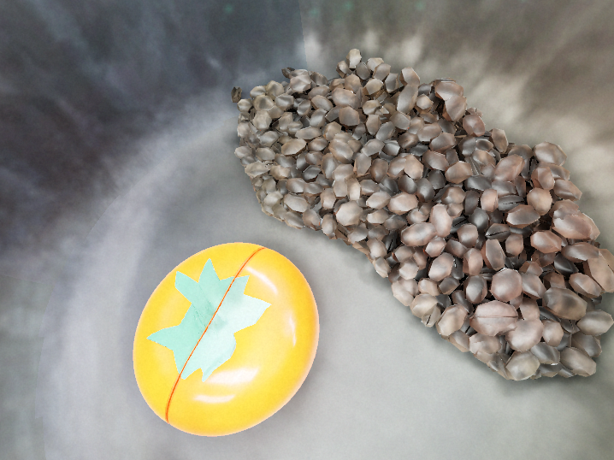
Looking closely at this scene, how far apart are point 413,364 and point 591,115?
0.363 feet

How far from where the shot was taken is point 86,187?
0.143 metres

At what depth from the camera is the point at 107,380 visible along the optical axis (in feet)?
0.399

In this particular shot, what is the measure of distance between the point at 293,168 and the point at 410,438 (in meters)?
0.122

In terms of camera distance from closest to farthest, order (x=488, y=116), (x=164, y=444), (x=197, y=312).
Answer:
1. (x=197, y=312)
2. (x=164, y=444)
3. (x=488, y=116)

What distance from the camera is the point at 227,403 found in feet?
0.248

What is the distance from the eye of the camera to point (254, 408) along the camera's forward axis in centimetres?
7.7

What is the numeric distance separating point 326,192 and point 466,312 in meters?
0.076

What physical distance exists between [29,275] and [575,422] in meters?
0.212

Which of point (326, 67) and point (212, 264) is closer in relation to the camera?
point (212, 264)

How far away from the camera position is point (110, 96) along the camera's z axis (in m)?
0.135

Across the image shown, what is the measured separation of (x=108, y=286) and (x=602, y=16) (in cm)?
21.3

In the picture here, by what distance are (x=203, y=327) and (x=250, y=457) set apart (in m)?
0.058

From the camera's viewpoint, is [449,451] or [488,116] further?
[488,116]

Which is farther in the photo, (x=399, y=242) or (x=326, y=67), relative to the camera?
(x=326, y=67)

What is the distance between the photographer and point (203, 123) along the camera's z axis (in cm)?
16.4

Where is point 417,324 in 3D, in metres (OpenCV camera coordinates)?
(0.045, 0.038, 0.115)

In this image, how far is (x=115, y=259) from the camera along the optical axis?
0.145 m

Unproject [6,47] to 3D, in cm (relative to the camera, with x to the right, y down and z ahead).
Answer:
(-10.4, -6.4, 10.3)

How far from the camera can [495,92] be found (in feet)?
0.406

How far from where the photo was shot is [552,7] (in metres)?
0.093

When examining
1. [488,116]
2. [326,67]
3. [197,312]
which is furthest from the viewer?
[326,67]

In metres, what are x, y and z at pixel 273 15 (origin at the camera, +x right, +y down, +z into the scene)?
(-0.015, -0.100, 0.134)
